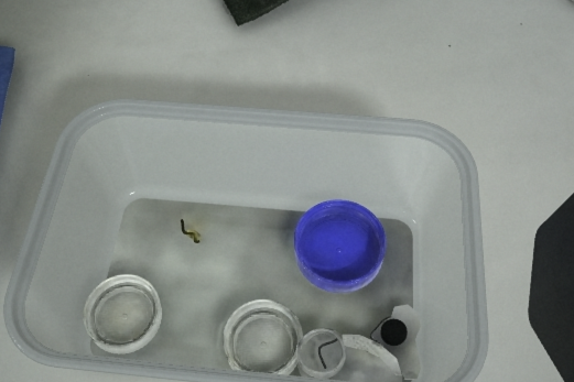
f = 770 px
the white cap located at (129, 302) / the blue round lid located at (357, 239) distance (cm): 10.3
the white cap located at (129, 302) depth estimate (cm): 32.9
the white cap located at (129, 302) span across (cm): 3.2
